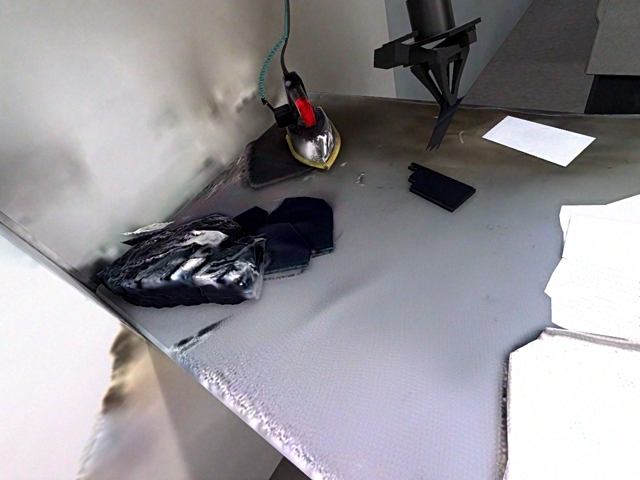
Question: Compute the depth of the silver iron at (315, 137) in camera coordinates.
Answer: About 75.1 centimetres

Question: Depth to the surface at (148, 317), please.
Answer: About 62.9 centimetres

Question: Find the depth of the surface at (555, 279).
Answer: About 47.3 centimetres

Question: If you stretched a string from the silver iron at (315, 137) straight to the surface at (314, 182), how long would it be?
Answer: About 9.3 centimetres

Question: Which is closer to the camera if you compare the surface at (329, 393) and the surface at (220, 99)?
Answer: The surface at (329, 393)

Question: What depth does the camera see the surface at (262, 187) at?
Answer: About 78.6 centimetres

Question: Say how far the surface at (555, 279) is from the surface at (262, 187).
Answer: About 56.3 centimetres

